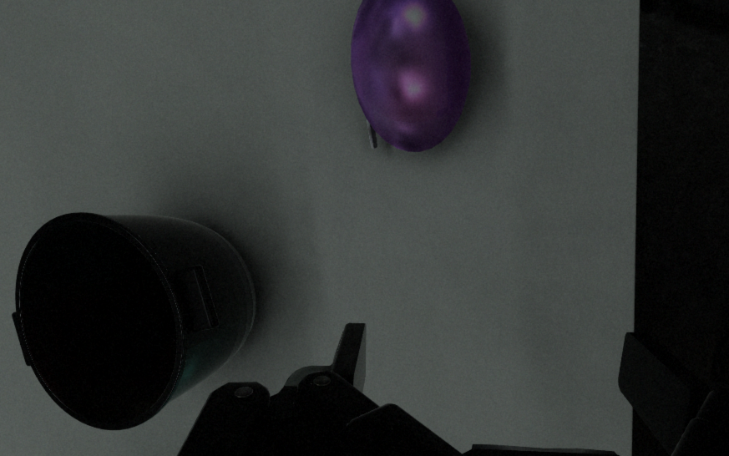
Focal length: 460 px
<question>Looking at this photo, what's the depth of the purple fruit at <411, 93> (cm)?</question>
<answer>20.8 cm</answer>
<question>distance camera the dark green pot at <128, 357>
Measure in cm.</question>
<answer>31.4 cm</answer>
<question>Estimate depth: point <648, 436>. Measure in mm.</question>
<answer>959 mm</answer>
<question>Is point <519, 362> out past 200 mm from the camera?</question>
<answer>Yes</answer>
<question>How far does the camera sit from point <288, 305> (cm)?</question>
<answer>30.9 cm</answer>
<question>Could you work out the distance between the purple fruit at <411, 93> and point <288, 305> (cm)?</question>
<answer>16.6 cm</answer>
